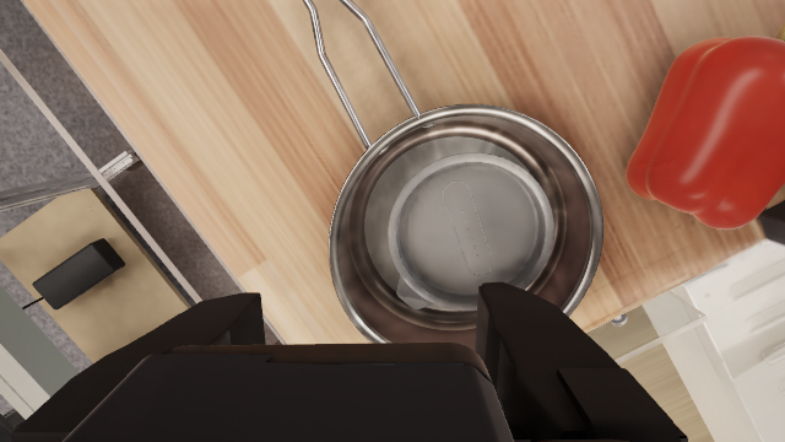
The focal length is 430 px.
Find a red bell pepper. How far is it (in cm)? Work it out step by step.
Pixel: (698, 146)
Edge pixels: (705, 40), (705, 224)
Size in pixels = 224 - 40 = 184 px
Real size ≈ 6.2 cm
Depth = focal length * real size / size in pixels = 430 * 6.2 / 184 = 14.5 cm
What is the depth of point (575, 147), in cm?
17.2
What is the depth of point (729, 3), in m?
0.158
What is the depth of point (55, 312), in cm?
77.1
